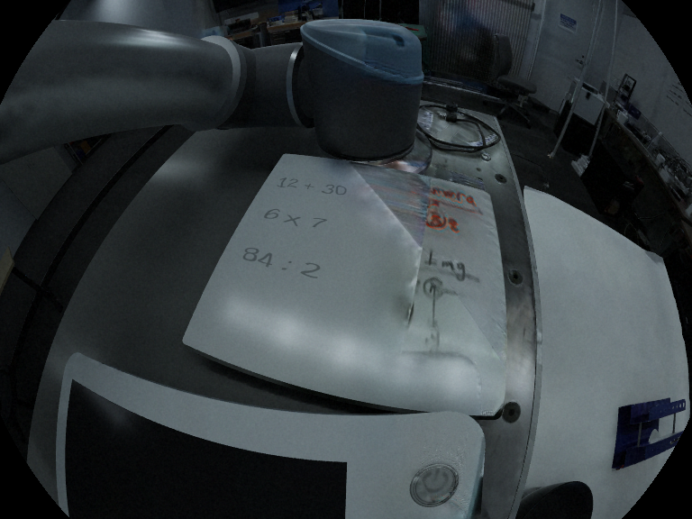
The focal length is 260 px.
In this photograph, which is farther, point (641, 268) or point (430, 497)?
point (641, 268)

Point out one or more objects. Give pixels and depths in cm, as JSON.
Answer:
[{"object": "black cable", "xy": [450, 107], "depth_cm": 35.2}, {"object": "paper sheet", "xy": [375, 264], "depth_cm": 18.2}]

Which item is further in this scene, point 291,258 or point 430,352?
point 291,258

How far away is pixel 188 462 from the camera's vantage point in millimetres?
96

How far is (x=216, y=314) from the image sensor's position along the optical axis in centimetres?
15.8

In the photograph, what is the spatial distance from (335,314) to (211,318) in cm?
8.4

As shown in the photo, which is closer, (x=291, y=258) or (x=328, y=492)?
(x=328, y=492)

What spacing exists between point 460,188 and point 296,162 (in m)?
0.162

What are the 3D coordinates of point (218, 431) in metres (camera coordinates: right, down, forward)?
(-0.069, 0.093, 0.108)

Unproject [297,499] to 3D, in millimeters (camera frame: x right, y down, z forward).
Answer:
(-24, 118, 88)

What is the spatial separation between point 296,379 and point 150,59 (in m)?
0.227

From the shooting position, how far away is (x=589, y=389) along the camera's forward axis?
273mm

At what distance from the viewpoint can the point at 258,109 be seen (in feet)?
0.755

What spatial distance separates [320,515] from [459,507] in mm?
69

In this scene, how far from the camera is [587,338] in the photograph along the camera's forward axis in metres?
0.323

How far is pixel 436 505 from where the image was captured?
3.22 inches

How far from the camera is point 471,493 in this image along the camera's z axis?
8.3 centimetres

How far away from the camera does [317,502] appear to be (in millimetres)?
88
